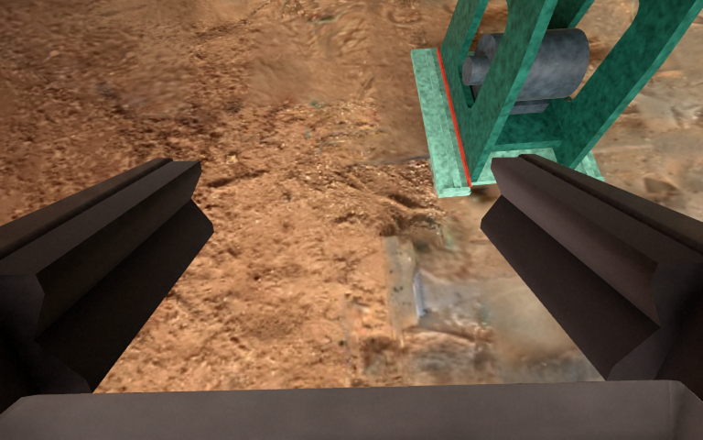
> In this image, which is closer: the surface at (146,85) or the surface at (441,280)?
the surface at (441,280)
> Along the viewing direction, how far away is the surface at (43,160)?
114.5 cm
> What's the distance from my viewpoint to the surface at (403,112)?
120.3 cm
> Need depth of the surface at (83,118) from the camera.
120.9 cm
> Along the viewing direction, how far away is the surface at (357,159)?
113.5 cm
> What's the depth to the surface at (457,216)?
105.3 cm
